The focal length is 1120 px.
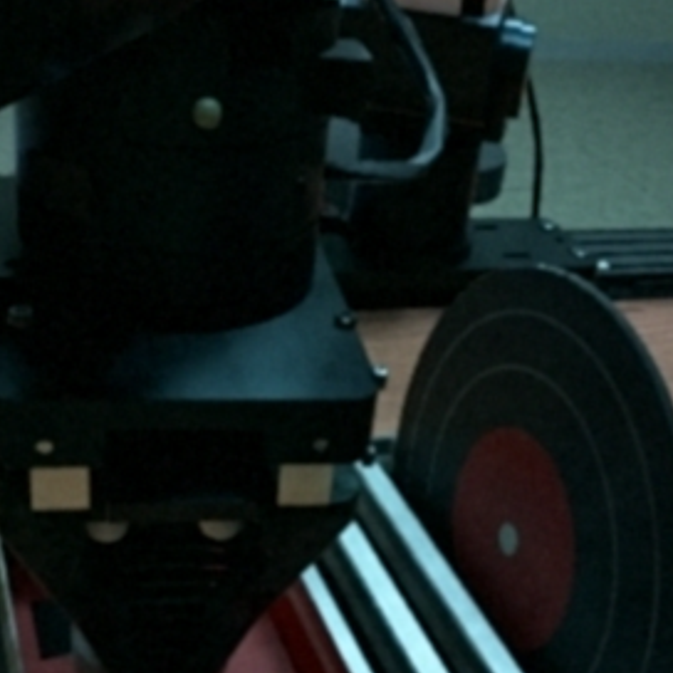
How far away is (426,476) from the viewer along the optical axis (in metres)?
0.330

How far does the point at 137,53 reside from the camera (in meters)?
0.184

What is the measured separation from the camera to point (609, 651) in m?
0.248

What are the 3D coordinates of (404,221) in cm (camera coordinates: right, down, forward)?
(3.3, -5.6, 55.9)

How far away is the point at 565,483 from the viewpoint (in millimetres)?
266

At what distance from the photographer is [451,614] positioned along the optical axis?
0.284 m

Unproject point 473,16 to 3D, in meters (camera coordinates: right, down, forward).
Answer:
(0.057, -0.133, 0.486)

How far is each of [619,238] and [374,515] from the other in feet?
1.254

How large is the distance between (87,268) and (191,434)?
3.6 cm

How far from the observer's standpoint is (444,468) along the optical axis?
1.051ft

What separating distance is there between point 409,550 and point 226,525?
11.4 centimetres

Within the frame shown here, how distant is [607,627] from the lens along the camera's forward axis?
0.817 feet

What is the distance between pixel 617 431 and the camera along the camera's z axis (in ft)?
0.815

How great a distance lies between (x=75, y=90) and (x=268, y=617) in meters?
0.187

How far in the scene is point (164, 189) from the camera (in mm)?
184

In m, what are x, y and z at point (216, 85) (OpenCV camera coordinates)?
(-0.019, -0.039, 0.179)

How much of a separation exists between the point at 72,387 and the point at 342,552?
144 millimetres
